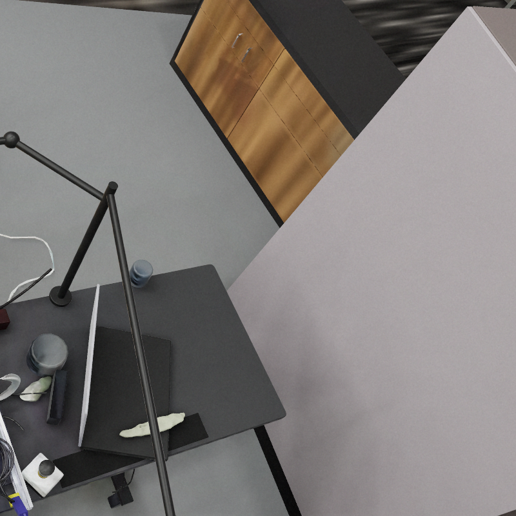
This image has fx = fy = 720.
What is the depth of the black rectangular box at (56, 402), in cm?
199.0
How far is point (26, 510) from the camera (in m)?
1.76
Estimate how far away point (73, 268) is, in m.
2.07
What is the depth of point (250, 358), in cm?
233.4
